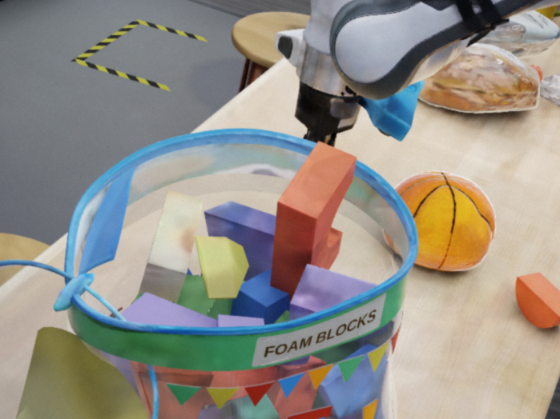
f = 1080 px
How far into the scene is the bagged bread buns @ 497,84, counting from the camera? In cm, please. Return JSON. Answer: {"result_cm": 165.3}
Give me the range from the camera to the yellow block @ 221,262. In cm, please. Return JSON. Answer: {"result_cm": 91.2}
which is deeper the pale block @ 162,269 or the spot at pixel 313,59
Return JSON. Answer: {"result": "spot at pixel 313,59"}
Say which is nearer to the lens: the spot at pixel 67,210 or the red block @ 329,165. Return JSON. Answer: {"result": "red block @ 329,165"}
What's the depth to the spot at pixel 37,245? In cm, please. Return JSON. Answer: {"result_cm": 180.1}
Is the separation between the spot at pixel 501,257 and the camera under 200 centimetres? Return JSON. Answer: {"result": true}
